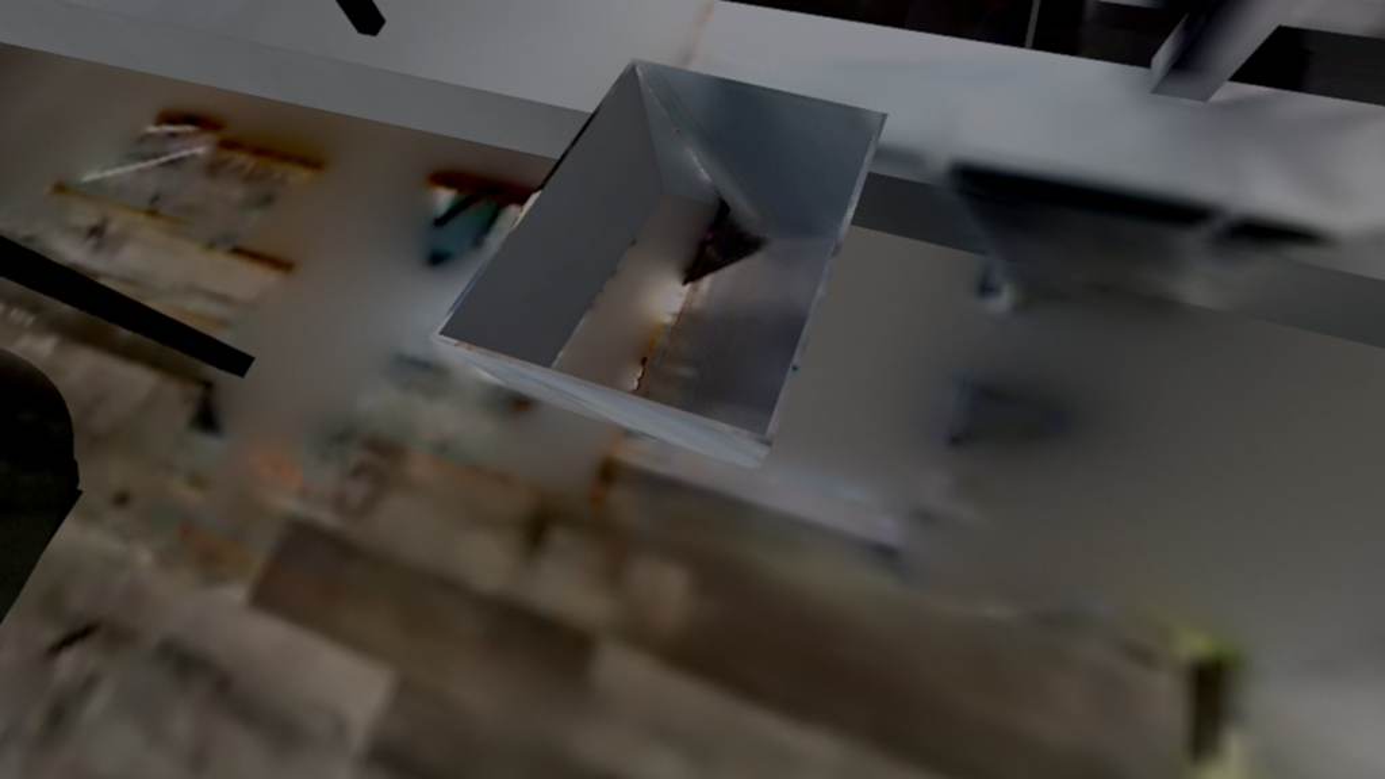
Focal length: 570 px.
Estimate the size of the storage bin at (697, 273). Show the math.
Physical span ≈ 37.8 cm
Opposite edges: (591, 417), (711, 75)
Apparent span = √((711 - 591)² + (417 - 75)²) = 362 px
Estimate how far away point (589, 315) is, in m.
0.719
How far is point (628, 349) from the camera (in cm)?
69.8
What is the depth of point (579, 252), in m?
0.656
